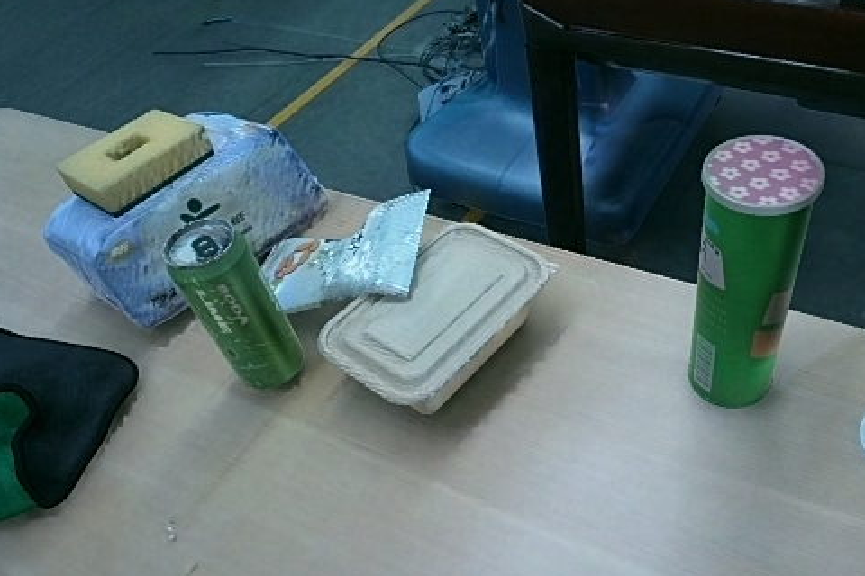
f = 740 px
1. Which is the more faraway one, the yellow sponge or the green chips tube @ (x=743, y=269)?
yellow sponge
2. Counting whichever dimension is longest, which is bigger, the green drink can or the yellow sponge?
green drink can
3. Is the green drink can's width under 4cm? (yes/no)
no
